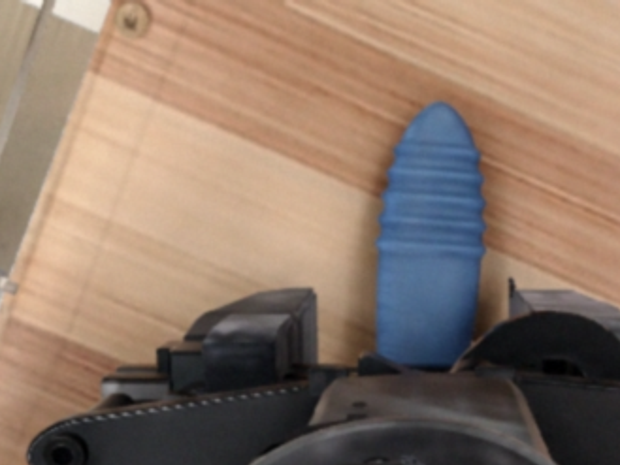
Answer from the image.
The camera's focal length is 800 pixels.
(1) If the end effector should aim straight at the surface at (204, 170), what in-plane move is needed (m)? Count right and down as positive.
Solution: (-0.05, -0.03)
